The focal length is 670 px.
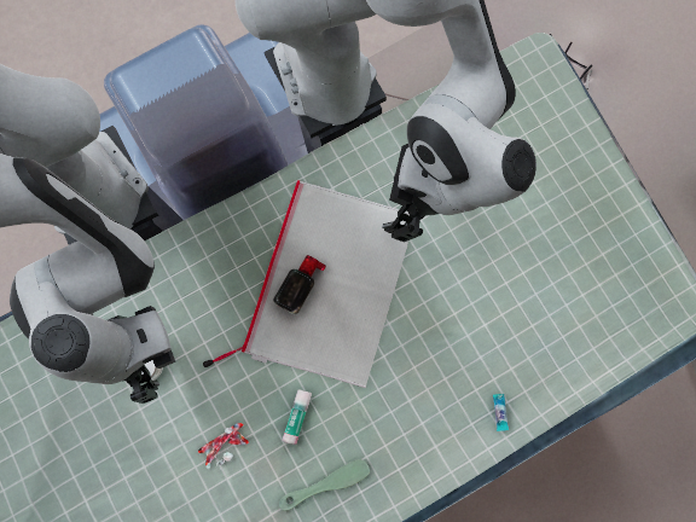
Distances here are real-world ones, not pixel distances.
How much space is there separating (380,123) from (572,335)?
552 millimetres

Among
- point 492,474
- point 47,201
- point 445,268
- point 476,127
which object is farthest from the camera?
point 445,268

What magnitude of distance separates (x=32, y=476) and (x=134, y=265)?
56.1cm

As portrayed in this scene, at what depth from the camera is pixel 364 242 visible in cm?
127.9

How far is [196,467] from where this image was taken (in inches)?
47.54

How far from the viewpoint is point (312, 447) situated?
3.953 feet

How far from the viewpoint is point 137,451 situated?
121.8 centimetres

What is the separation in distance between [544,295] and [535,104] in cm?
38.8

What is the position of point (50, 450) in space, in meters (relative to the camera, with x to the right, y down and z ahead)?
(-0.529, 0.337, 1.224)

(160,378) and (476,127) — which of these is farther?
(160,378)

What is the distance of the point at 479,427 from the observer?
1.20 m

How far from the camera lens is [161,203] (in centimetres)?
152.4

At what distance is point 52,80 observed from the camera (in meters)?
0.95

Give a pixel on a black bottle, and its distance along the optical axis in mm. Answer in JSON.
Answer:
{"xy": [303, 285], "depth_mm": 1236}

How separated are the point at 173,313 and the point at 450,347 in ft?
1.70

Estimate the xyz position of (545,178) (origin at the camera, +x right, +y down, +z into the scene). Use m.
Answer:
(0.387, -0.162, 1.293)

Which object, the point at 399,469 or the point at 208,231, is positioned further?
the point at 208,231

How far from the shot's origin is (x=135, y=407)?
123.5 cm
